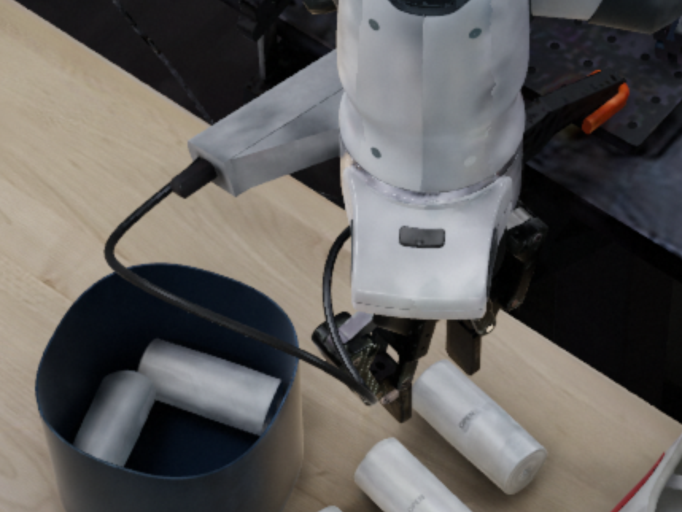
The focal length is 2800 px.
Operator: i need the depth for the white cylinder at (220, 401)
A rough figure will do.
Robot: 5 ft
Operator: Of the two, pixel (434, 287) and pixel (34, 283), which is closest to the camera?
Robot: pixel (434, 287)
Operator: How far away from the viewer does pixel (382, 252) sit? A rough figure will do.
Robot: 4 ft
